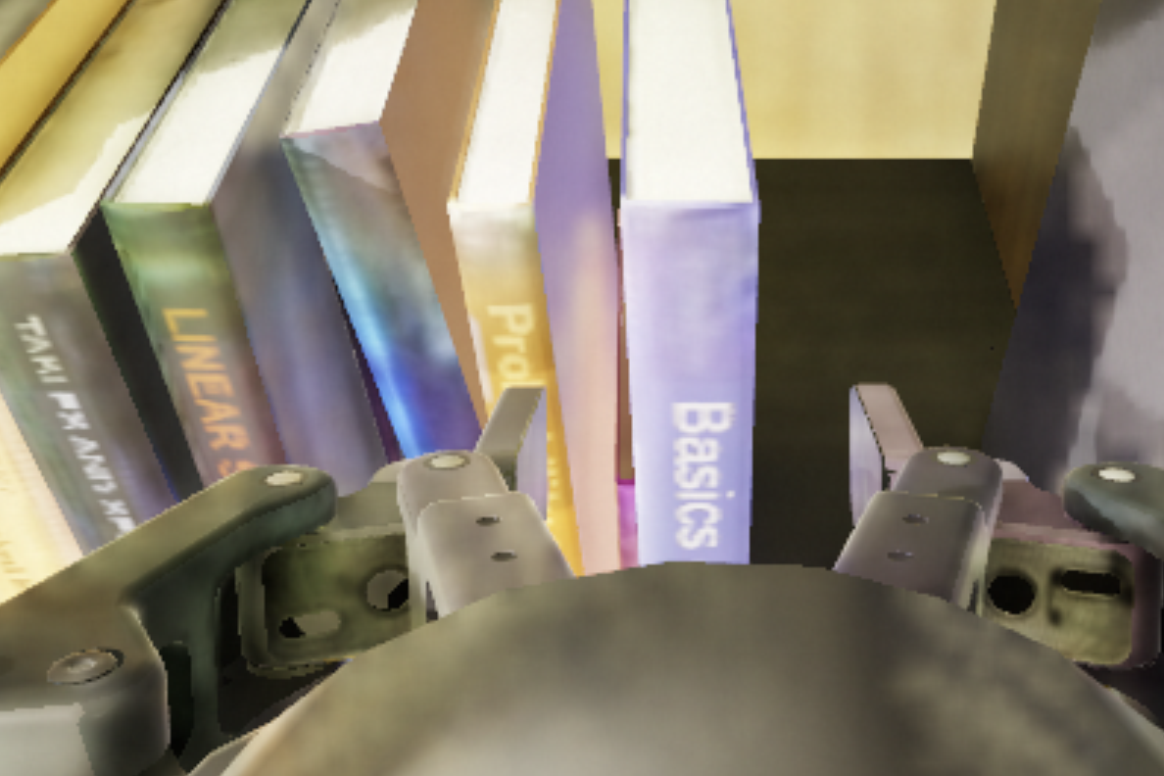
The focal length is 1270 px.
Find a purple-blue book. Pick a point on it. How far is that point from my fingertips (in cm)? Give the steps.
Where the fingertips would meet: at (701, 443), depth ~ 20.4 cm
Purple-blue book: at (698, 418), depth ~ 25.4 cm
Ahead = object depth - fingertip depth = 25.4 - 20.4 = 5.0 cm
Right of the fingertips ~ -0.1 cm
Down from the fingertips ~ 0.4 cm
Distance = sqrt(ahead**2 + right**2 + down**2) = sqrt(5.0**2 + (-0.1)**2 + 0.4**2) = 5.0 cm
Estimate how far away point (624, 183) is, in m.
0.23
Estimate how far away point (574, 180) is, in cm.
30.7
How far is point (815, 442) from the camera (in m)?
0.50
